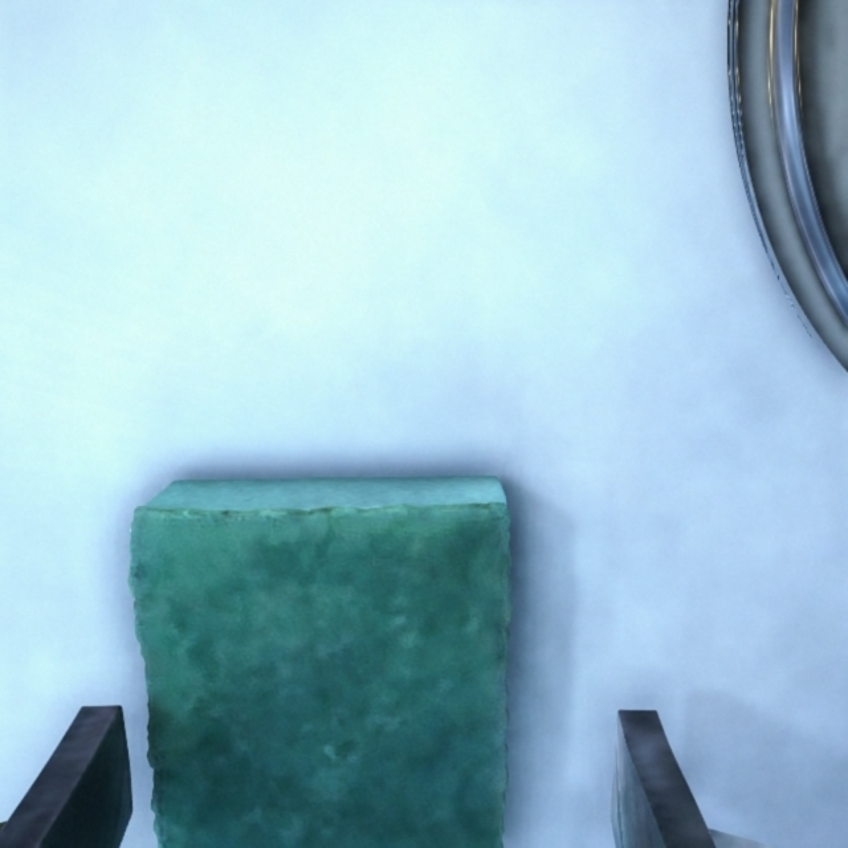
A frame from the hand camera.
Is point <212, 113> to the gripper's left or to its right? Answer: left
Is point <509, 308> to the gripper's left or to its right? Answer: right
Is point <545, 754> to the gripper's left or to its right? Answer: right
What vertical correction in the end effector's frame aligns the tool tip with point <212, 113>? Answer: up by 10.3 cm
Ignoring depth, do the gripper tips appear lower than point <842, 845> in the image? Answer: no
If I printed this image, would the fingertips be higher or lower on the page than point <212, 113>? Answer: lower
